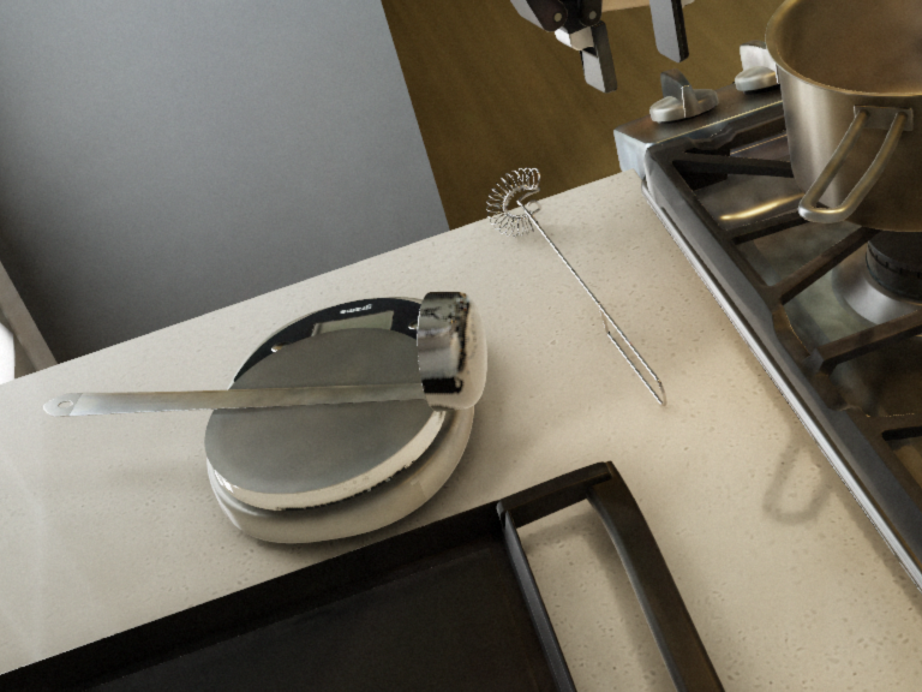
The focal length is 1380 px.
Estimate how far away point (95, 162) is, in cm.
208.9
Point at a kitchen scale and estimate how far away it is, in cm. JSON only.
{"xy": [396, 454], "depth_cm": 75.9}
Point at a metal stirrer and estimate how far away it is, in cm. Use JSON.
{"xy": [536, 188], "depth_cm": 95.3}
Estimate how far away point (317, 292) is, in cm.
97.1
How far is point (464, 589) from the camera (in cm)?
70.8
